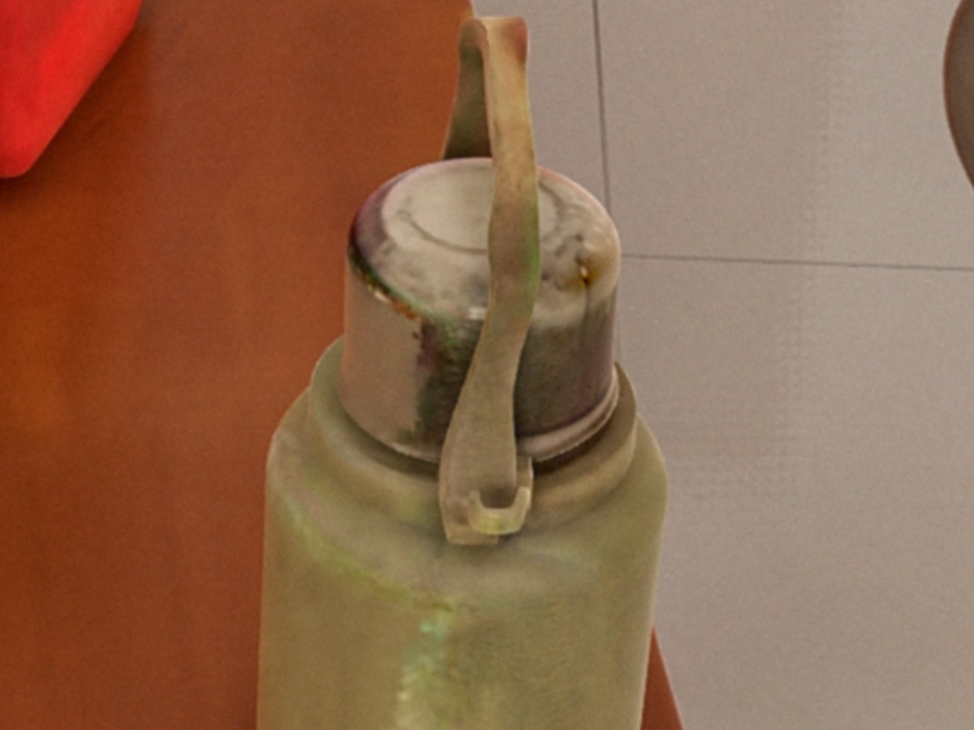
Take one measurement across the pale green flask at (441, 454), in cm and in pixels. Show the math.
Physical size ≈ 10.2 cm
Opposite edges: (269, 448), (663, 463)
Size in the image = √((663 - 269)² + (463 - 448)²) = 394 px
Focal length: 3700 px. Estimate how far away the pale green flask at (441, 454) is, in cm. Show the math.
Distance from the camera = focal length × physical size / size in the image = 3700 × 10.2 / 394 = 95.8 cm
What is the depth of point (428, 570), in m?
0.918
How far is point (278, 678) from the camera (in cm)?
97.4
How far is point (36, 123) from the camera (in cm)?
123.0
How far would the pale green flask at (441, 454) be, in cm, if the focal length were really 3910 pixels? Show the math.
Distance from the camera = focal length × physical size / size in the image = 3910 × 10.2 / 394 = 101.2 cm
